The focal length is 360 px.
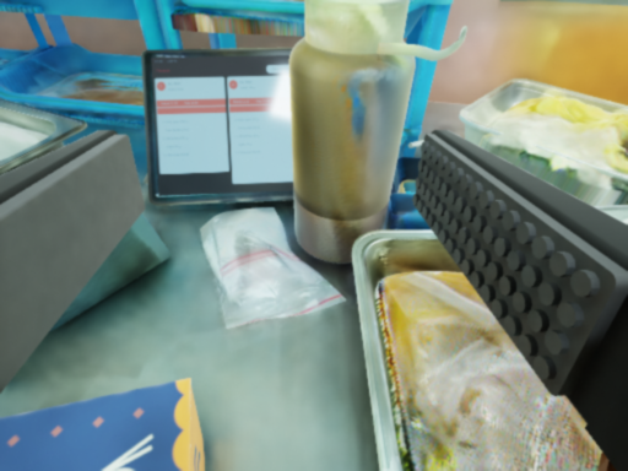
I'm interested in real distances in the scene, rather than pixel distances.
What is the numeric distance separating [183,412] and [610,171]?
0.452 m

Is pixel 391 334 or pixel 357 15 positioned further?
pixel 391 334

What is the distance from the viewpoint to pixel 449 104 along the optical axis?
1.928 ft

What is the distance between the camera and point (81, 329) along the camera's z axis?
283 millimetres

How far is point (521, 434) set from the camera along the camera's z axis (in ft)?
0.656

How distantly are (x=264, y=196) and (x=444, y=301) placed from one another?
0.214 meters

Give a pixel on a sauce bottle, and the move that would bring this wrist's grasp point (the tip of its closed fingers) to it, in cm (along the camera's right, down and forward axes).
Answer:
[369, 107], offset (4.5, -5.8, 12.3)

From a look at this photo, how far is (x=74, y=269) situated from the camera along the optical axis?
2.57 inches

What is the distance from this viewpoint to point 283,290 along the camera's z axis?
0.305 meters

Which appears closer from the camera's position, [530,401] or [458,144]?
[458,144]

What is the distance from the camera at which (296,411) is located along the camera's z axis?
0.787 feet

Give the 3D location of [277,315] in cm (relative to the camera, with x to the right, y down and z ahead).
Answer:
(-2.9, 6.5, 29.3)

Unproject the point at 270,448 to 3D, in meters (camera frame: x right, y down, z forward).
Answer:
(-0.027, 0.131, 0.224)

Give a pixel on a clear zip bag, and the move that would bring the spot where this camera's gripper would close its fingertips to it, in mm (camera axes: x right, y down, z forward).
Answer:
(250, 288), offset (-43, 68, 198)

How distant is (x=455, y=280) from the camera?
0.285m

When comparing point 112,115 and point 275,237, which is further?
point 112,115

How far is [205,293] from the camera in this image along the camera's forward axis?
309mm

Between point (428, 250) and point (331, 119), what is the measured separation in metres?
0.141

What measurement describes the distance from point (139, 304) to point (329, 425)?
0.180 m
